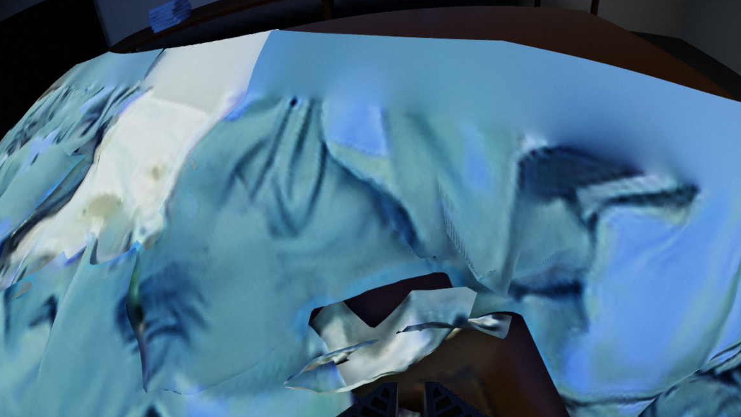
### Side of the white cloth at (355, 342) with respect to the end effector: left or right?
left

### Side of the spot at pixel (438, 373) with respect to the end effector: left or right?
right

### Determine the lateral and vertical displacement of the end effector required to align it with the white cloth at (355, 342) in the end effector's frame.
left 0.041 m, down 0.060 m

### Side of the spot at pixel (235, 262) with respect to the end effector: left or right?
left

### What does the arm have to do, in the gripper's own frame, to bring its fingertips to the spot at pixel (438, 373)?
right 0.023 m, down 0.087 m, forward 0.134 m

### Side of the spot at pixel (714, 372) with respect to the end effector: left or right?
right

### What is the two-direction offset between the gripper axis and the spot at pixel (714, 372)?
right 0.225 m, down 0.072 m

